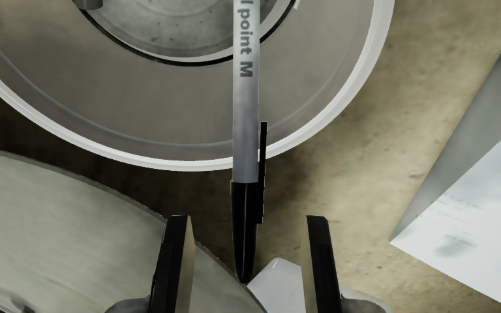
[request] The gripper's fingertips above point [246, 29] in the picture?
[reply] no
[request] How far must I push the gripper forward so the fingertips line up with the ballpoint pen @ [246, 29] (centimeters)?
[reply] about 3.8 centimeters
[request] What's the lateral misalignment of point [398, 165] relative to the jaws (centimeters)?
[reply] right by 8.3 centimeters
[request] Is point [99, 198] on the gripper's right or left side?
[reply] left
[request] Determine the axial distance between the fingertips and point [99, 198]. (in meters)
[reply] about 0.010 meters
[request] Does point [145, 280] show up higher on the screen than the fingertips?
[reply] no
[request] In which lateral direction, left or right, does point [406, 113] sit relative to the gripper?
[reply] right
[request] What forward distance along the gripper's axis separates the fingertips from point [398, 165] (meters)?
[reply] about 0.084 meters
